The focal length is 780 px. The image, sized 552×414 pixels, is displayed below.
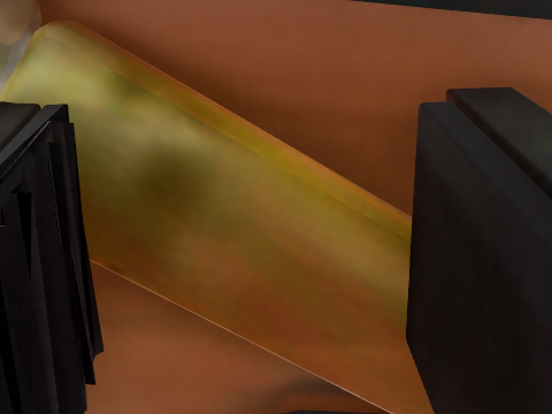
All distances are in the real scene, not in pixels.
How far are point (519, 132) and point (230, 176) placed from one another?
0.028 metres

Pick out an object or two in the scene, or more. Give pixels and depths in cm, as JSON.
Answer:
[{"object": "yellow lighter", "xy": [251, 261], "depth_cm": 8.2}]

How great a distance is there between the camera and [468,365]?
0.204ft

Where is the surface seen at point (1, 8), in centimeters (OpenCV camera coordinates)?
(-2.5, -1.8, 7.2)

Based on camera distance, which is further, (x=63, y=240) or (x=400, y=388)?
(x=400, y=388)

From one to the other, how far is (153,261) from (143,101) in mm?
17

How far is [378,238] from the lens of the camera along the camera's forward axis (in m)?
0.082

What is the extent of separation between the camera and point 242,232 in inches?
3.17

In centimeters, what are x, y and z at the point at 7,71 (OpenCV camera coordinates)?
(-2.6, -1.3, 7.4)

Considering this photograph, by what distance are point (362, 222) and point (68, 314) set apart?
0.102 feet

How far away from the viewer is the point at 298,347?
0.283 ft

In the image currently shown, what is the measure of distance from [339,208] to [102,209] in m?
0.024

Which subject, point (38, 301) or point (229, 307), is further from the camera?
point (229, 307)

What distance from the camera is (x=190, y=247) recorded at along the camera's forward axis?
0.265 ft

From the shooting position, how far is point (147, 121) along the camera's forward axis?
7.5 cm

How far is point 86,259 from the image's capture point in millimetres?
80

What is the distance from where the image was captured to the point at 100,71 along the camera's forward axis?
7.4cm
